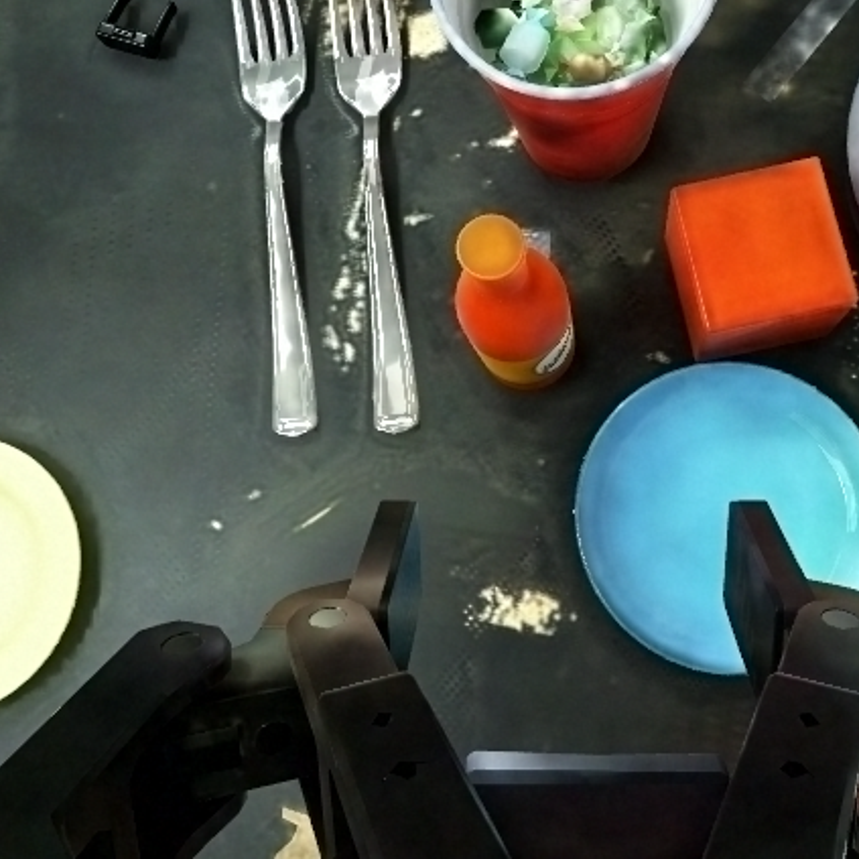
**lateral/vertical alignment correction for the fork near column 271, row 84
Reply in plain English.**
Approximately 10.8cm left and 7.9cm up.

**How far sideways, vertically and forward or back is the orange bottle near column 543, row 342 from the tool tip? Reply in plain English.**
0.5cm left, 1.0cm up and 9.9cm forward to reach the orange bottle near column 543, row 342.

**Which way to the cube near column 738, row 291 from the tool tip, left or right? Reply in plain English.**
Pretty sure it's right.

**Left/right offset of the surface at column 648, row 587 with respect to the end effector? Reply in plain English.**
Roughly 2.9cm right.

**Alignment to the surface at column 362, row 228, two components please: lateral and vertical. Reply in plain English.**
Just 7.1cm left and 2.9cm up.

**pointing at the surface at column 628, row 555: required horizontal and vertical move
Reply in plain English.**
Just 2.3cm right and 6.7cm down.

